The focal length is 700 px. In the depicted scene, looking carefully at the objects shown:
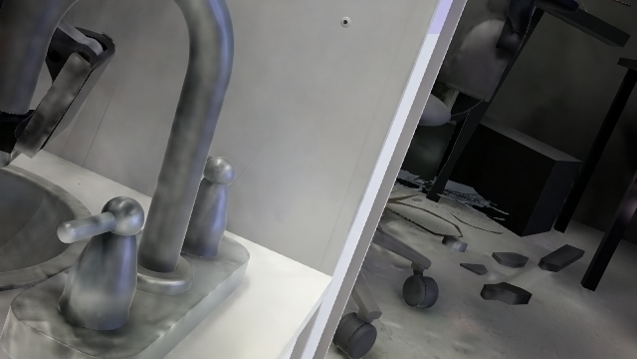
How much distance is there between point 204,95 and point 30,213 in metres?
0.18

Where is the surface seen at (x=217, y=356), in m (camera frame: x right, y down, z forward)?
(-0.046, 0.080, 0.316)

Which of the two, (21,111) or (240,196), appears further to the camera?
(240,196)

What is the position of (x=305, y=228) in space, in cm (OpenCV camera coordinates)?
(-0.9, 3.1, 44.4)

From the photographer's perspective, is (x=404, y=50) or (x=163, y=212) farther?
(x=404, y=50)

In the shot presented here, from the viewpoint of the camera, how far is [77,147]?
47.4 cm

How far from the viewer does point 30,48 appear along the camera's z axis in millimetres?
246

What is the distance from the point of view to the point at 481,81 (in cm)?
142.9

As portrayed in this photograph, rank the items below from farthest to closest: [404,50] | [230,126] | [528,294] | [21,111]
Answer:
1. [528,294]
2. [230,126]
3. [404,50]
4. [21,111]

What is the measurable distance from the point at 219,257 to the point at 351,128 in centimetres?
11.4

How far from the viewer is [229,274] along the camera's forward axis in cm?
36.3

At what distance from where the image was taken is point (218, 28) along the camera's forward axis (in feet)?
0.95

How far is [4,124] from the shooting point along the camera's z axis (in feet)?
1.05

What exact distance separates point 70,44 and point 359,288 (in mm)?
1061

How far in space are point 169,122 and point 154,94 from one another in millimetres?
20

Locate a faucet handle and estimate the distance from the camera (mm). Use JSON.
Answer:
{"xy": [94, 299], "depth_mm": 272}

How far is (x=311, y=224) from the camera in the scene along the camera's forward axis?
0.44m

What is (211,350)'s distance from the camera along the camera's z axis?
0.32 metres
